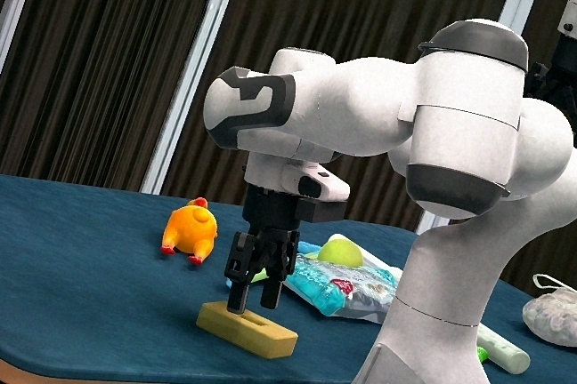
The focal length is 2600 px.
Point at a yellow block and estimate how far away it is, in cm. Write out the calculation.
Pixel: (247, 338)
Edge pixels: (201, 308), (292, 351)
Size in pixels = √((292 − 201)² + (351 − 308)²) = 101 px
True size ≈ 12.9 cm
Depth = focal length × true size ÷ size in pixels = 2600 × 12.9 ÷ 101 = 332.1 cm
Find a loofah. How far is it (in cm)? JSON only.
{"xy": [576, 308], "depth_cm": 390.1}
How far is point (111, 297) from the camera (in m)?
3.290
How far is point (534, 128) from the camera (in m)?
2.855
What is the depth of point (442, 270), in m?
3.125
